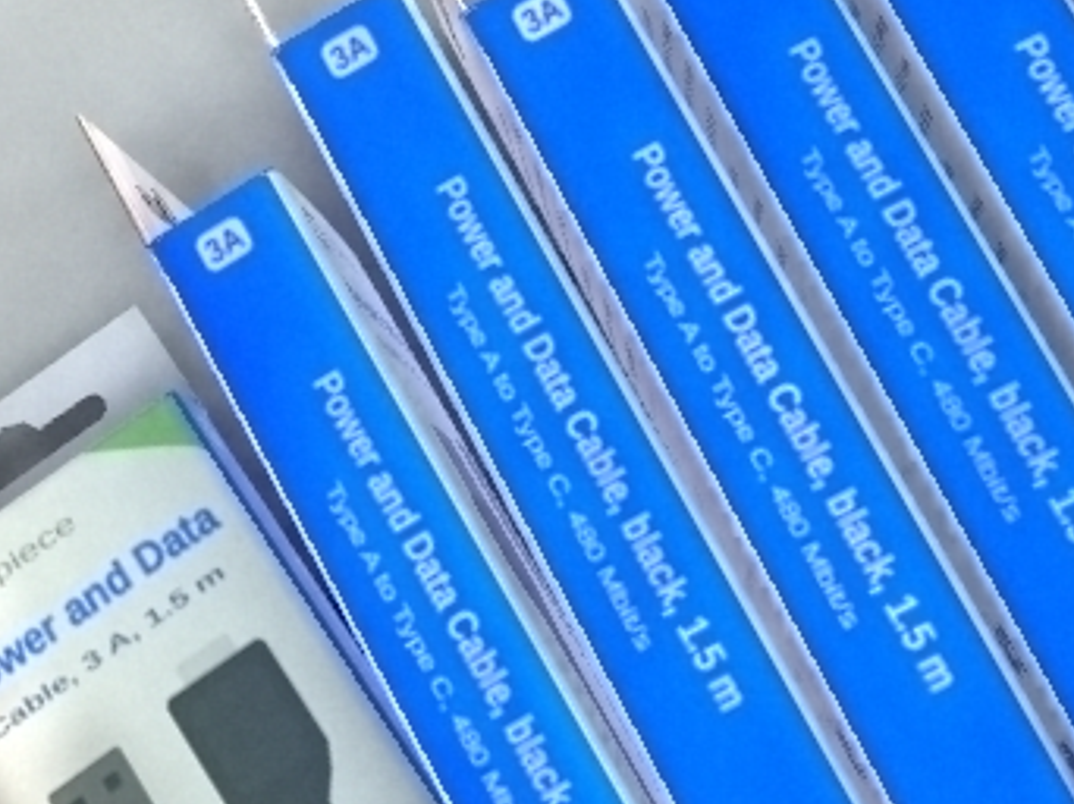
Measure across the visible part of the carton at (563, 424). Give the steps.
True size: about 2.3 cm
Opposite edges: (487, 468), (630, 388)
Size in the image = sqrt((630 - 487)^2 + (468 - 388)^2) = 164 px
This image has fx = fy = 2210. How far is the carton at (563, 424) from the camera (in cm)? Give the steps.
Distance = focal length * true size / size in the image = 2210 * 2.3 / 164 = 31.0 cm
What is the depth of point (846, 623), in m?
0.287
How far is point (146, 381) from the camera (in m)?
0.380
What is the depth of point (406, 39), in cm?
32.2
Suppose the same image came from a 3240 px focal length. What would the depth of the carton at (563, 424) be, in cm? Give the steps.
Distance = focal length * true size / size in the image = 3240 * 2.3 / 164 = 45.4 cm
